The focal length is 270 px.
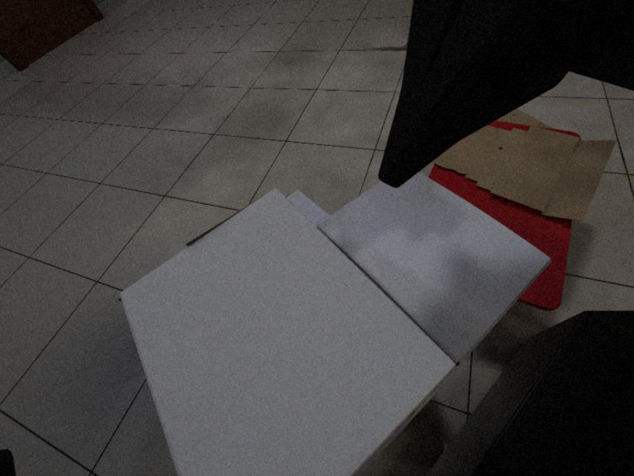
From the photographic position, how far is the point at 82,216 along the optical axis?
1203mm

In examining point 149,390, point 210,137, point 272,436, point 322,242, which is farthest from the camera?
point 210,137

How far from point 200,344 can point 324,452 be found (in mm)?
72

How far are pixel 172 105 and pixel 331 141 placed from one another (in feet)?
3.44

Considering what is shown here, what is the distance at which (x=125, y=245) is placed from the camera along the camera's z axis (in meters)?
1.06

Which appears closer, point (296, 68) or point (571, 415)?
point (571, 415)

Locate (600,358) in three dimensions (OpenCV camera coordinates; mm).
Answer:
(435, 183, 396)

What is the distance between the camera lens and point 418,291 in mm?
187

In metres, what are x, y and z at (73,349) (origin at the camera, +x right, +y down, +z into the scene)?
(-0.746, 0.344, 0.862)

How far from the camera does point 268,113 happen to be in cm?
136.1

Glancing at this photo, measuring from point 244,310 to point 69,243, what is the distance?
1.38 meters

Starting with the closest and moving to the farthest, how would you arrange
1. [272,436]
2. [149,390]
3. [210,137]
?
[272,436] → [149,390] → [210,137]

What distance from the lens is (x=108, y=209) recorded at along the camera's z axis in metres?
1.19

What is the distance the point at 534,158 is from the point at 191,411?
0.83 m

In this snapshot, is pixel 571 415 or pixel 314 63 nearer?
pixel 571 415

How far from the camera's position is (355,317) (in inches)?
4.85

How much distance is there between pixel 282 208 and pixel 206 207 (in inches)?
39.77

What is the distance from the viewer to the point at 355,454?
0.10m

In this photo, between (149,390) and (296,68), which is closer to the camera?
(149,390)

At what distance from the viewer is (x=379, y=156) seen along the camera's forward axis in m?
1.05

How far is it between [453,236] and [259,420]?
7.07 inches

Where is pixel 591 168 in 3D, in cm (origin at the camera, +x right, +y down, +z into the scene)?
(61.3, -15.5, 57.9)

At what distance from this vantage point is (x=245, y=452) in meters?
0.10
